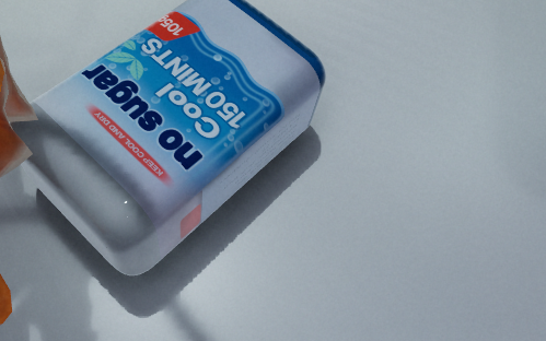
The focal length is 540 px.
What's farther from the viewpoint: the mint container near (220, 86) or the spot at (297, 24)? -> spot at (297, 24)
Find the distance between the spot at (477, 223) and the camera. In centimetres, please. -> 20.7
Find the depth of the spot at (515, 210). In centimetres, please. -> 21.2
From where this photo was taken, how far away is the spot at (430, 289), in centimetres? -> 19.3
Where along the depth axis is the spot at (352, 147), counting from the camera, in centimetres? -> 21.6
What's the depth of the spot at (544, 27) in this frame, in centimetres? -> 25.9
